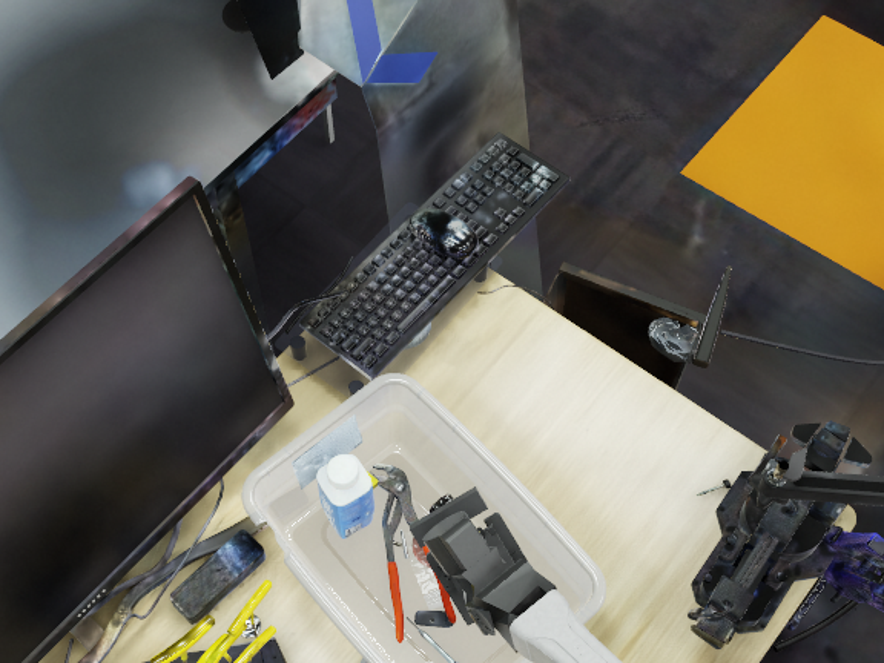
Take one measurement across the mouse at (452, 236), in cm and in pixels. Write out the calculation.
Actual size: about 10.7 cm
Edges: (411, 216), (477, 249)
Size in the image = sqrt((477 - 411)^2 + (249 - 216)^2) = 74 px
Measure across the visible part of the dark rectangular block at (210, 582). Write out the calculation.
Actual size: about 12.9 cm
Edges: (179, 612), (256, 541)
Size in the image = sqrt((256 - 179)^2 + (612 - 541)^2) = 105 px
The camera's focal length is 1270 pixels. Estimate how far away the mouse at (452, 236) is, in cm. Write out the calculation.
Depth = focal length * actual size / size in the image = 1270 * 10.7 / 74 = 183.6 cm
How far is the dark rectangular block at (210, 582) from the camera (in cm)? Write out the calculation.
Depth = focal length * actual size / size in the image = 1270 * 12.9 / 105 = 156.0 cm
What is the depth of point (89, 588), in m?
1.540
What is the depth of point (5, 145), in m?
2.031
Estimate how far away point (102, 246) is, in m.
1.924
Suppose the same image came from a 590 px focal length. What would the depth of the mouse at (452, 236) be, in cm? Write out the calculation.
Depth = focal length * actual size / size in the image = 590 * 10.7 / 74 = 85.3 cm
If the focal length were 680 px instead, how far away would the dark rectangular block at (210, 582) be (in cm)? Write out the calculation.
Depth = focal length * actual size / size in the image = 680 * 12.9 / 105 = 83.5 cm
